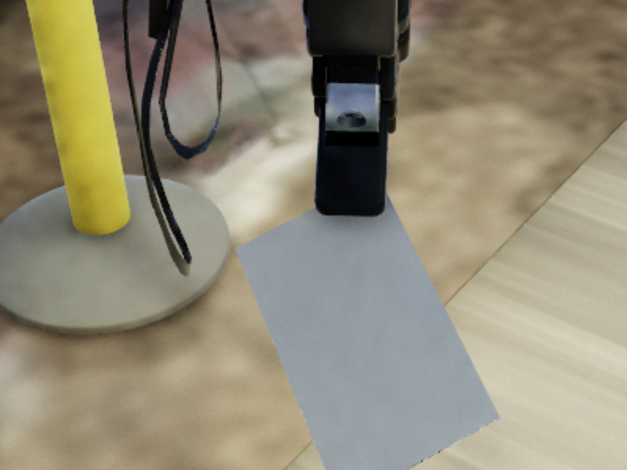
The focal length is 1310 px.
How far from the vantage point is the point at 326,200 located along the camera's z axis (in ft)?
1.342

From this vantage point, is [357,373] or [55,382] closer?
[357,373]

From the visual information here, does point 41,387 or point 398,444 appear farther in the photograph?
point 41,387

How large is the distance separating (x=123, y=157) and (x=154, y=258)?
0.334 metres

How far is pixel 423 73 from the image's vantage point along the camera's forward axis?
2.279 metres

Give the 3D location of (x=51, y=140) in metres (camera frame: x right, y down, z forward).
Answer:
(-0.425, -0.154, 2.162)

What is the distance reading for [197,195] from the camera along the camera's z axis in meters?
1.980

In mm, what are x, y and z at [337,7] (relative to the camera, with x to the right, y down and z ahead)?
(7, -70, 399)

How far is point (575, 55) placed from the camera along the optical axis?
2304 mm

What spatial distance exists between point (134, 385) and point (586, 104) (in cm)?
93.0

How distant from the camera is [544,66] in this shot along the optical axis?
227.8 cm

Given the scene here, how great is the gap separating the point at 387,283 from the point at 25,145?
1.824m

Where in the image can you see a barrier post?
[104, 246]

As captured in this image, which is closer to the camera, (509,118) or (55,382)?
(55,382)

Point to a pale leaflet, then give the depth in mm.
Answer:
[321,307], 402 mm

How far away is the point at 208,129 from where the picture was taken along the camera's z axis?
7.108ft

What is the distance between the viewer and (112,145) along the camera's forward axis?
1.785 metres

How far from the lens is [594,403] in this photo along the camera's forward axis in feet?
5.383

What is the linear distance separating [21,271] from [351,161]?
4.857 feet
